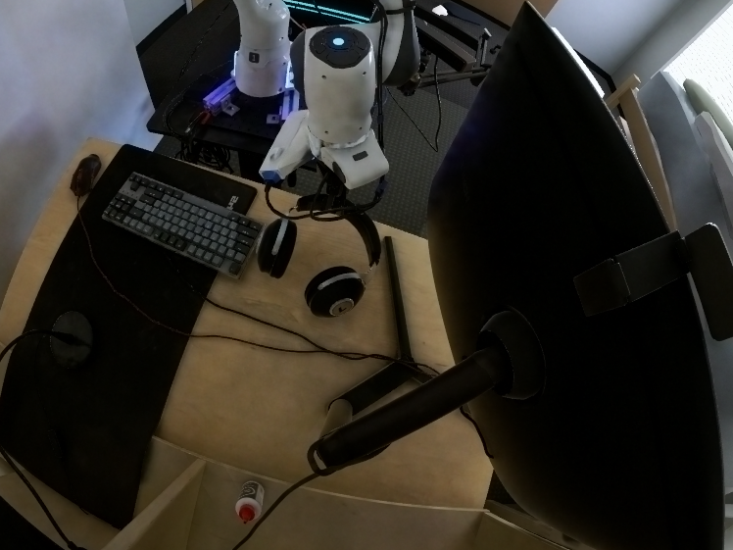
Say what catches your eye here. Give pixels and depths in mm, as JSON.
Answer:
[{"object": "headphones", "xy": [334, 295], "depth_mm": 565}, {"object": "black gooseneck desk lamp", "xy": [68, 342], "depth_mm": 472}, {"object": "webcam", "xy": [706, 243], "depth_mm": 156}, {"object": "black desk mat", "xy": [127, 387], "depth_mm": 516}, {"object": "black monitor", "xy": [629, 431], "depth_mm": 204}]

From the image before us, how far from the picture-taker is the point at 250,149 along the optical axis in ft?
2.518

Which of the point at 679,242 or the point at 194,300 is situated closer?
the point at 679,242

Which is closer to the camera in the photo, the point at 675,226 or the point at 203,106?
the point at 203,106

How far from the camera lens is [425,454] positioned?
0.622m

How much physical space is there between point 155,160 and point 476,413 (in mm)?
856

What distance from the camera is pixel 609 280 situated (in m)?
0.197

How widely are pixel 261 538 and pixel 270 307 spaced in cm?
46.1

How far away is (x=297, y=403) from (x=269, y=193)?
445mm

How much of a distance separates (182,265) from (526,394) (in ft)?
2.090

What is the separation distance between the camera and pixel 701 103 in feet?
2.642

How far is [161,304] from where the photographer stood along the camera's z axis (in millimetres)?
583

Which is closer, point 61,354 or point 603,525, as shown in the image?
point 603,525

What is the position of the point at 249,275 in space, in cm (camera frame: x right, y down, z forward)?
(-23.4, 0.2, 64.9)

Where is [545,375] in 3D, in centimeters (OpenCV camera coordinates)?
(18.7, 10.5, 31.0)

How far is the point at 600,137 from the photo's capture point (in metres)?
0.216

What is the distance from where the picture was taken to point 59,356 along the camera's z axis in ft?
1.536

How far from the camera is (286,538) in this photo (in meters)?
0.492
